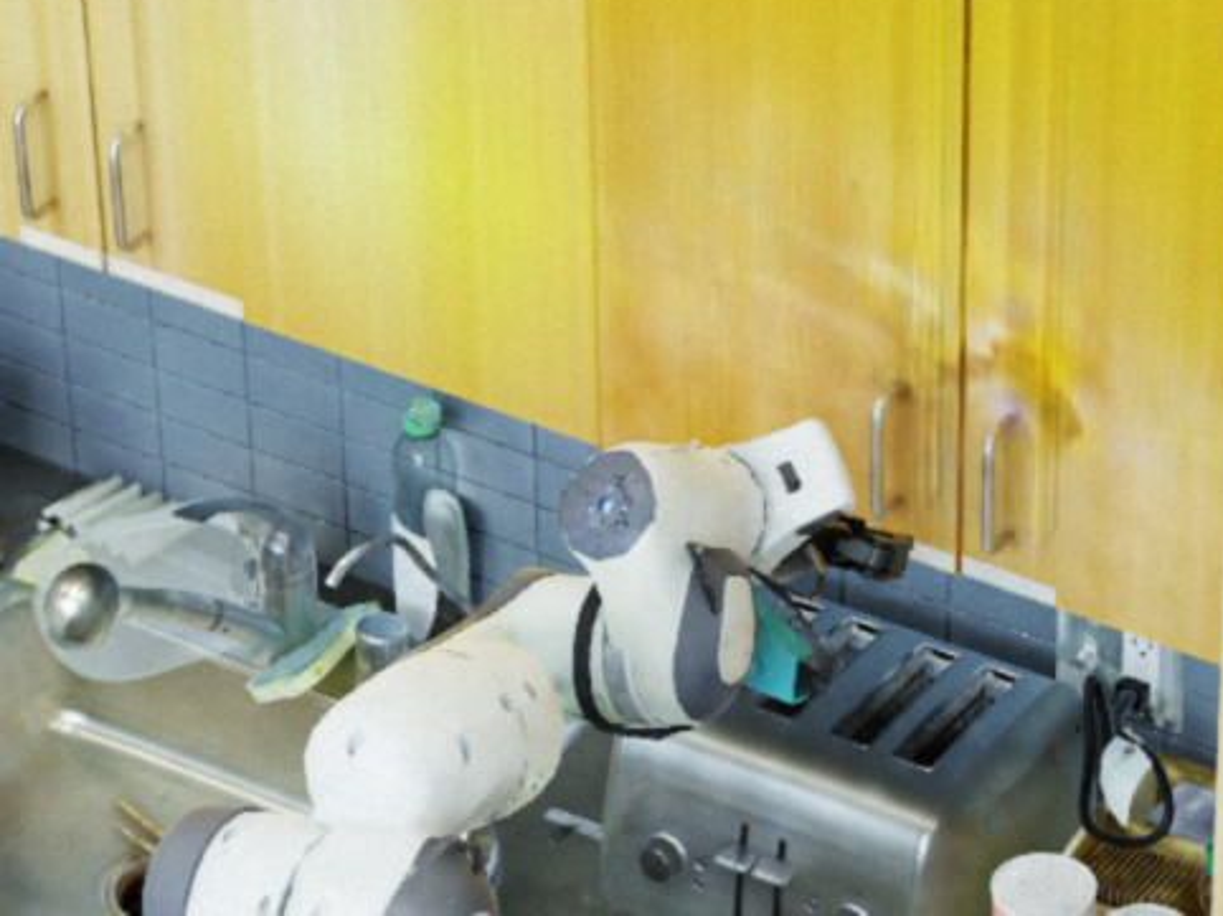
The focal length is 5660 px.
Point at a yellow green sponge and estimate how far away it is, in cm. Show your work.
Position in the image: (315, 655)
Edges: (258, 702), (376, 601)
Apparent size = sqrt((376 - 258)^2 + (702 - 601)^2) = 155 px
Real size ≈ 12.7 cm
Depth = focal length * real size / apparent size = 5660 * 12.7 / 155 = 463.8 cm
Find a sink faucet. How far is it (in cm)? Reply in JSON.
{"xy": [69, 597], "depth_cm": 443.1}
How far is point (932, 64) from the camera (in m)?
3.776
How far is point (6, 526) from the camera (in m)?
4.838
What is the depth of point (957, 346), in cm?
388.4
